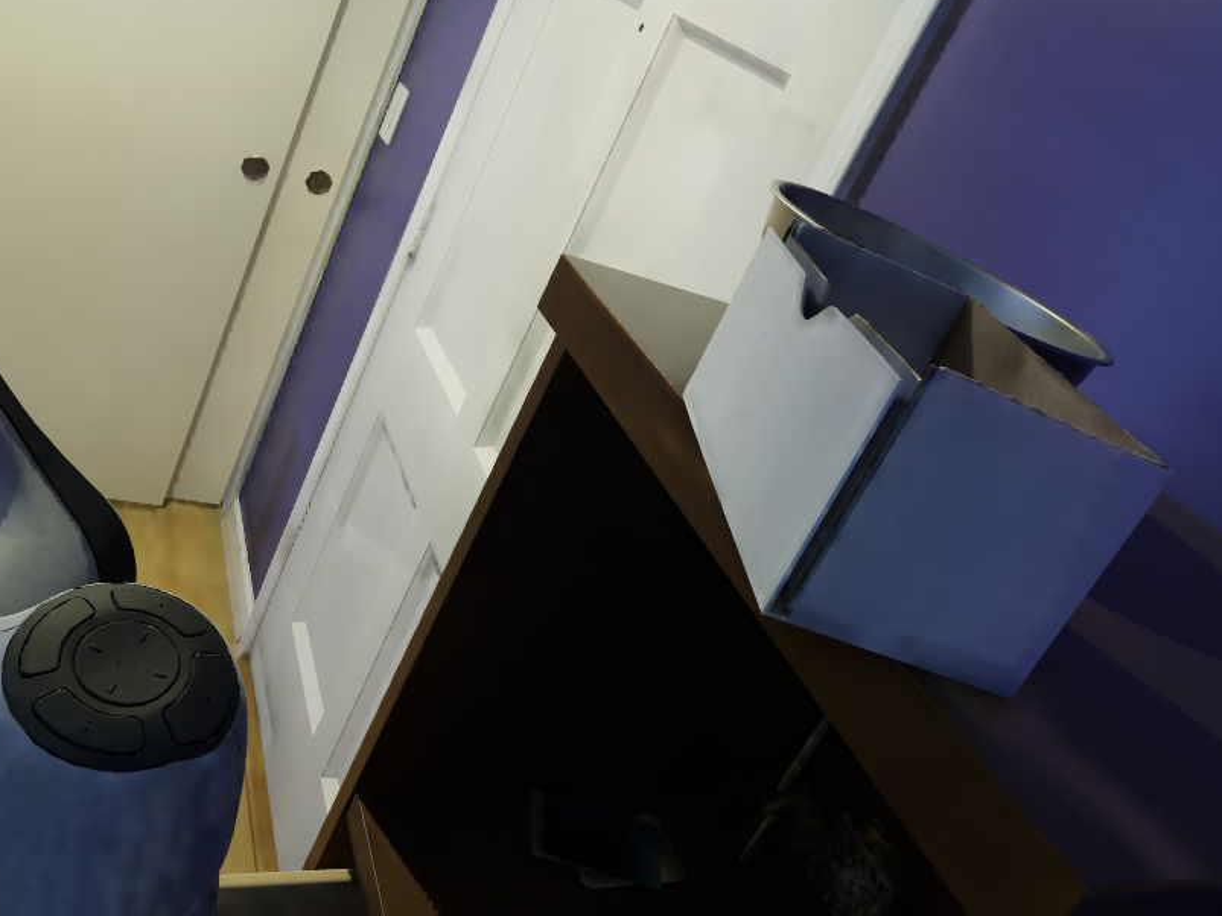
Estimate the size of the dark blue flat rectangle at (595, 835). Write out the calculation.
Real size ≈ 8.4 cm
Edge pixels: (545, 819), (658, 857)
Size in the image = √((658 - 545)² + (857 - 819)²) = 119 px
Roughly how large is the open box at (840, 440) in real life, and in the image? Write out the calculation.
Real size ≈ 15.6 cm
Edge pixels: (697, 367), (1101, 574)
Size in the image = √((1101 - 697)² + (574 - 367)²) = 454 px
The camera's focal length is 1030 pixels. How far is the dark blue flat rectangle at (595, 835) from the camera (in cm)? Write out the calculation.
Distance = focal length · real size / size in the image = 1030 · 8.4 / 119 = 72.7 cm
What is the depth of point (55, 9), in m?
1.980
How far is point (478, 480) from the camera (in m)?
1.496
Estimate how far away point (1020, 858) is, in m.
0.259
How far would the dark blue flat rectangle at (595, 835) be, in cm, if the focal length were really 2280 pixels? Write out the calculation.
Distance = focal length · real size / size in the image = 2280 · 8.4 / 119 = 160.9 cm
